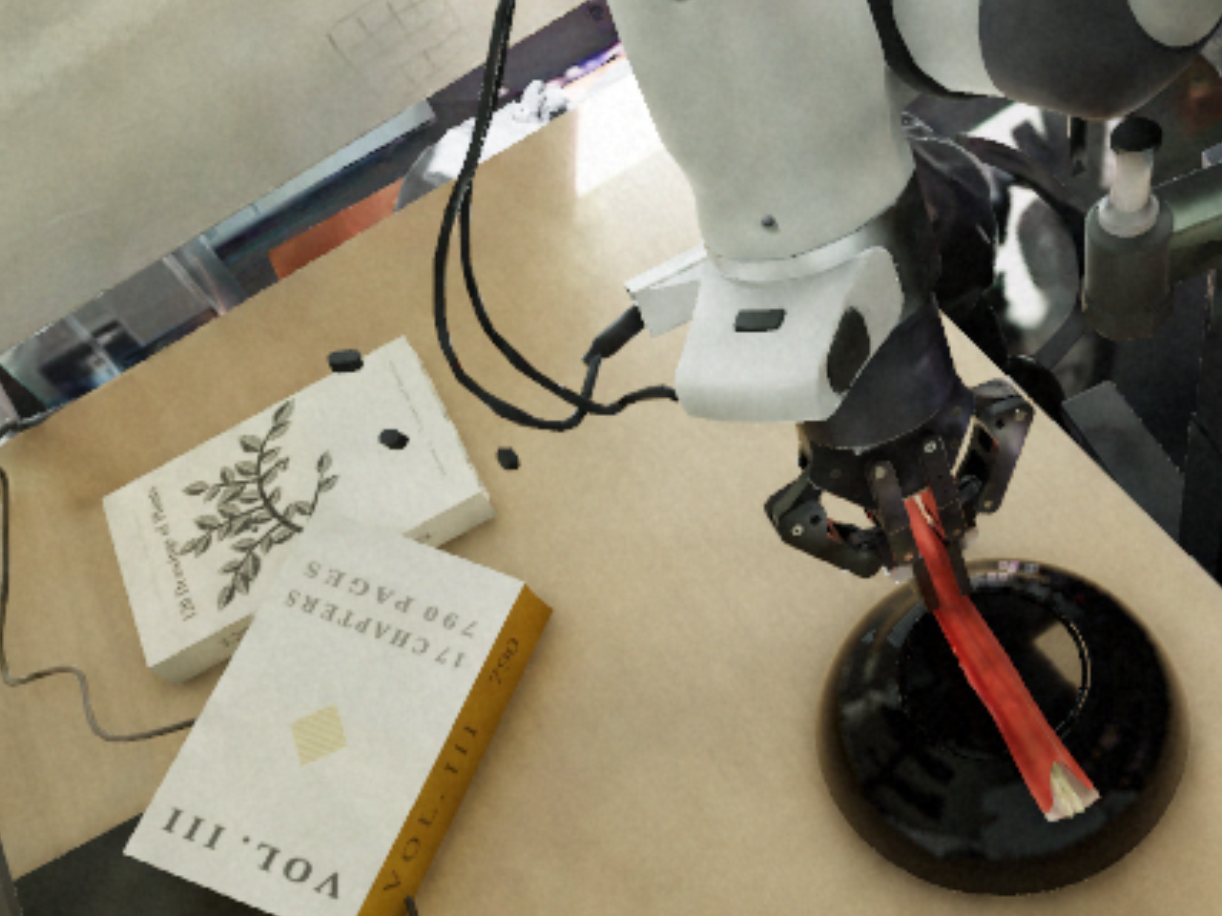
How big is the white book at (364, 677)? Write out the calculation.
Real size ≈ 22.5 cm
Opposite edges: (253, 906), (429, 546)
Size in pixels = √((429 − 253)² + (906 − 546)²) = 401 px
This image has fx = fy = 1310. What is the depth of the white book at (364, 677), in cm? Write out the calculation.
Depth = focal length × real size ÷ size in pixels = 1310 × 22.5 ÷ 401 = 73.5 cm
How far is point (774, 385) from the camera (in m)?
0.478
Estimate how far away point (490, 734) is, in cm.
78.0
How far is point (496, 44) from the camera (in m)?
0.513
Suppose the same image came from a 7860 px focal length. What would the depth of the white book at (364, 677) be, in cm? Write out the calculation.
Depth = focal length × real size ÷ size in pixels = 7860 × 22.5 ÷ 401 = 441.0 cm
